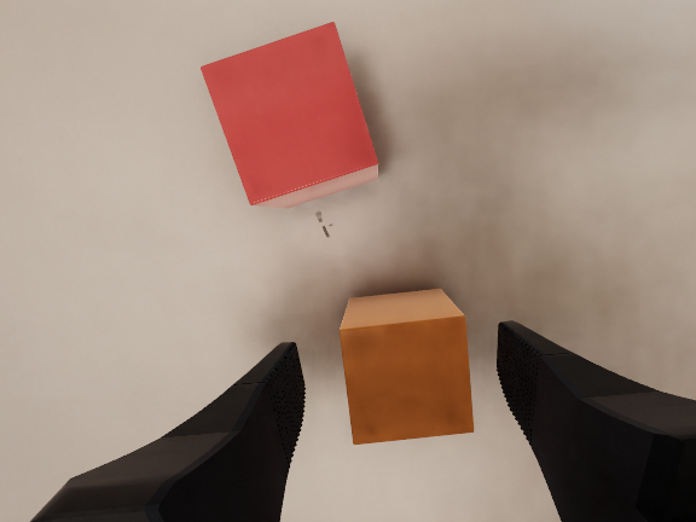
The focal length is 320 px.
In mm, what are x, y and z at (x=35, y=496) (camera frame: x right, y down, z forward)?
(-143, 109, 169)

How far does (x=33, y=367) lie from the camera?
6.28 inches

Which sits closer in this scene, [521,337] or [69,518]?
[69,518]

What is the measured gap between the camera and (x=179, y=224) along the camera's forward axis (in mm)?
144

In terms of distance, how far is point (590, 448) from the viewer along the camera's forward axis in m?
0.06

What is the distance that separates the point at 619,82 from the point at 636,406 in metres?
0.13

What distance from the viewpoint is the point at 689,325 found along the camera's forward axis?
0.13m

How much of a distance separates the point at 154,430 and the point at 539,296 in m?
0.18

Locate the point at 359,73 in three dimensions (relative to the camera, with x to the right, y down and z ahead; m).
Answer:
(0.006, -0.074, 0.129)

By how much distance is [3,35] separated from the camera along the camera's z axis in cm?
14.1

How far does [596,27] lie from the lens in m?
0.12

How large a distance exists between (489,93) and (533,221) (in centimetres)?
5.5

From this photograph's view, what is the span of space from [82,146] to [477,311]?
0.579 ft

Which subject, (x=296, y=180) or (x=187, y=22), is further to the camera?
(x=187, y=22)

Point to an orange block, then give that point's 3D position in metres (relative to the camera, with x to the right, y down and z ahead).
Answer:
[388, 366], at (0.014, 0.034, 0.102)

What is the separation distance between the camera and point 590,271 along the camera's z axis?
0.425 ft

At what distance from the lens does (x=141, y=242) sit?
0.482 ft

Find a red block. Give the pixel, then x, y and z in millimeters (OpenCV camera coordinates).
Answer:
(278, 86), at (-18, -49, 94)

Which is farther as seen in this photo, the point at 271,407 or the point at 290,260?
the point at 290,260
